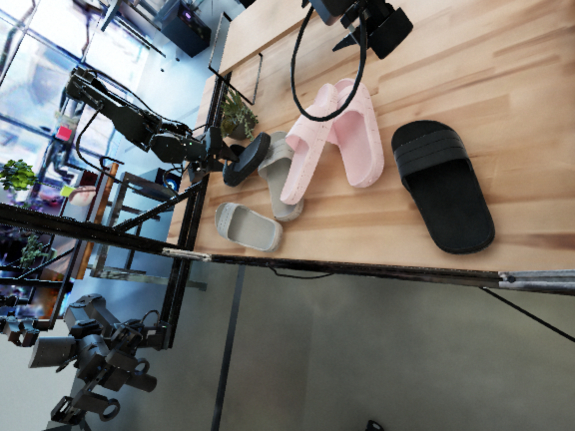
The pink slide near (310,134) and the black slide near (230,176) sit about 28.2 cm from each other.
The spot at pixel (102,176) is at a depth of 170.5 cm.
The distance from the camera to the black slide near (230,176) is 69.2 cm.
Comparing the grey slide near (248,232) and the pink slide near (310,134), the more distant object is the grey slide.
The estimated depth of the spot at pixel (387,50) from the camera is 32.5 cm.
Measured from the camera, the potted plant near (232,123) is 75.4 cm away.
